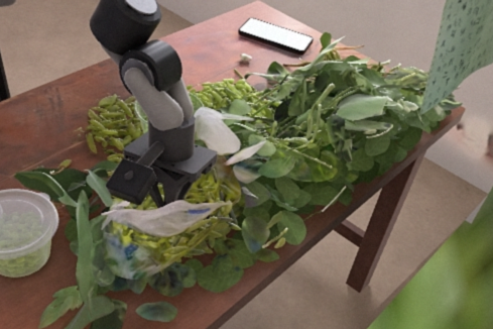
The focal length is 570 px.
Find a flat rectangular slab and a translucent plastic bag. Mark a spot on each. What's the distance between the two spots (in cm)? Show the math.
Flat rectangular slab: pixel (293, 44), depth ≈ 125.2 cm
Translucent plastic bag: pixel (126, 258), depth ≈ 74.6 cm
Offset in the image plane ≈ 51.8 cm
Depth offset = 125.2 − 74.6 = 50.6 cm
Distance = √(offset in the image plane² + depth offset²) = √(51.8² + 50.6²) = 72.4 cm
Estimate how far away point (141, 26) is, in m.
0.612
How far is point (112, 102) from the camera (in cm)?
101.3
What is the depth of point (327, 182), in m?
0.905
